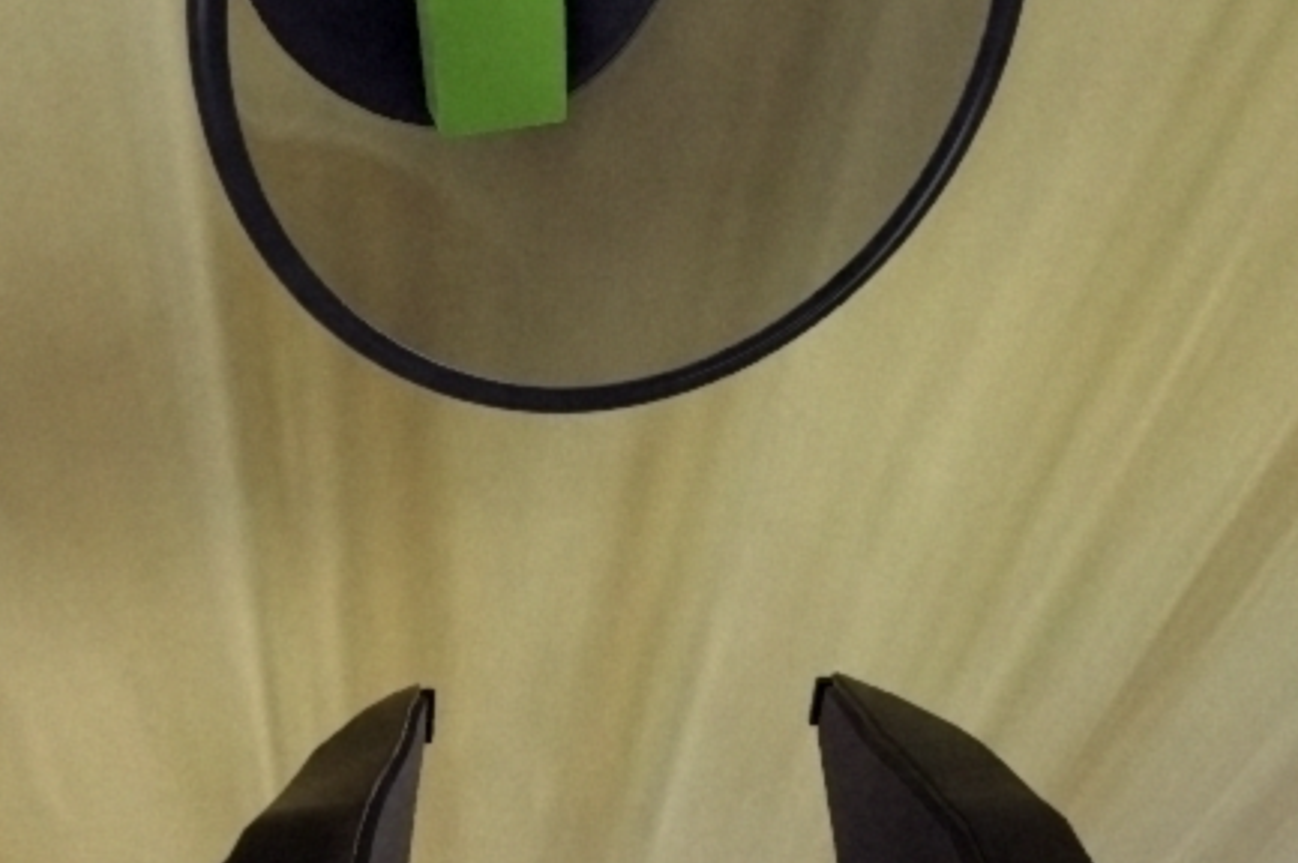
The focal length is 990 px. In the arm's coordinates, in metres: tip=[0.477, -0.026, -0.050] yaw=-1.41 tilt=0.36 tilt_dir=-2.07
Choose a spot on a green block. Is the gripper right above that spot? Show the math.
Green block: pixel (469, 1)
Where the gripper would land: (499, 404)
Gap right in the image ≈ 0.014 m, ignoring height (the point only appears left of the landing spot because of the viewpoint)
Gap up in the image ≈ 0.025 m
Image right, in the arm's axes = (cos(yaw), sin(yaw)) = (cos(-1.41), sin(-1.41)) = (0.160, -0.987)
Image up, in the arm's axes = (-sin(yaw), cos(yaw)) = (0.987, 0.160)
Move = gap right × image right + gap up × image up = 0.014 × (0.160, -0.987) + 0.025 × (0.987, 0.160) = (0.027, -0.010) m
New position = tip + move = (0.477, -0.026) + (0.027, -0.010) = (0.504, -0.036) m
Length of the move = √(0.027² + (-0.010)²) = 0.029 m
Lined up (within 0.02 m)? 0.029 ≥ 0.02, so no
